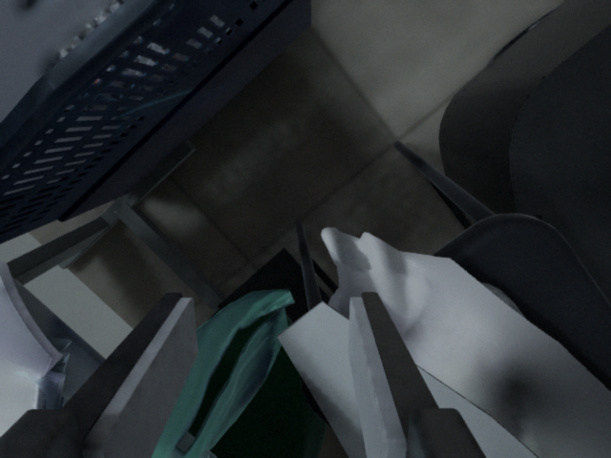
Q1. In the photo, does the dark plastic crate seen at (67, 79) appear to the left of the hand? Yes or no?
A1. Yes

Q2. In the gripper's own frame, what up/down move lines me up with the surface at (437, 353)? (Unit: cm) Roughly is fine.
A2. You'd move 13 centimeters down.

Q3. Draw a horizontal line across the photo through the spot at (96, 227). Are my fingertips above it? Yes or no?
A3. No.

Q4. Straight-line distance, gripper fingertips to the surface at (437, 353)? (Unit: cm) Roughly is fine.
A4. I'd put it at 25 centimeters.

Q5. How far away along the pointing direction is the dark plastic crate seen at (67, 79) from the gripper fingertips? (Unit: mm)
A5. 222 millimeters.

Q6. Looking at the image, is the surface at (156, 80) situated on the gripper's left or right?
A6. Hmm, left.

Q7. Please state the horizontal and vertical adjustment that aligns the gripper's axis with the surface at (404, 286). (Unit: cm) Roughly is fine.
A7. Shift 8 centimeters right and 7 centimeters down.

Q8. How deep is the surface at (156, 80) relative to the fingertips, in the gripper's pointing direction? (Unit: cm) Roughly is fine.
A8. Still 38 centimeters.

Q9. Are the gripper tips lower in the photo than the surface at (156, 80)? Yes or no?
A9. Yes.

